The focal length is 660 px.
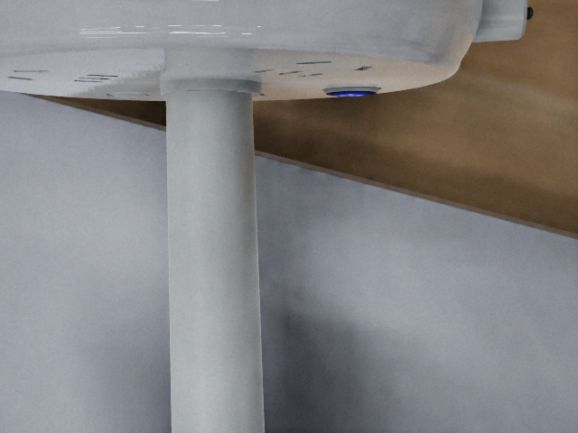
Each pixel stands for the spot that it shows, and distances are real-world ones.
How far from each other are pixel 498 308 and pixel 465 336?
0.043 feet

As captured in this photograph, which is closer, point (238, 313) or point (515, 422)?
point (238, 313)

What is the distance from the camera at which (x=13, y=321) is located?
209 millimetres

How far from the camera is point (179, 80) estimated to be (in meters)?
0.145

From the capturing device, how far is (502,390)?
19.9 cm

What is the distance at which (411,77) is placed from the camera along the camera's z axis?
0.478 feet

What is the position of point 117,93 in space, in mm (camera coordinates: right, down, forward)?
(-46, -33, 178)

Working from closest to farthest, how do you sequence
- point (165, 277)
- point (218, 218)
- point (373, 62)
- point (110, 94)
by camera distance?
point (373, 62), point (218, 218), point (110, 94), point (165, 277)

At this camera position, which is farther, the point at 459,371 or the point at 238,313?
the point at 459,371

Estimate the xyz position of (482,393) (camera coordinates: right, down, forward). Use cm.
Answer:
(5.9, 5.4, 19.9)

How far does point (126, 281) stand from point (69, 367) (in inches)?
1.36

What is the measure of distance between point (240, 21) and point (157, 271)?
4.68 inches

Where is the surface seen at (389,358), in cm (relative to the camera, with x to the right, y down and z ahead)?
(3.1, 4.3, 20.0)

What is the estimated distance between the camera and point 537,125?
208 millimetres

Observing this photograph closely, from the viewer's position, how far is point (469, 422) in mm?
201

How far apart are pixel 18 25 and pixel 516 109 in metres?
0.155

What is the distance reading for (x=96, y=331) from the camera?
0.207m

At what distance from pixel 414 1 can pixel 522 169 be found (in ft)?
0.382

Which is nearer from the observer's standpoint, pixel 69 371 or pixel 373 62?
pixel 373 62

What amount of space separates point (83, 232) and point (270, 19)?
0.125 meters

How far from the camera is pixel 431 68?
0.130 meters

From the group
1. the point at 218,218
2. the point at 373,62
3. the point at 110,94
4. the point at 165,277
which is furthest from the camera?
the point at 165,277

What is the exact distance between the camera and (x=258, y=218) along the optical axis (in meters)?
0.198
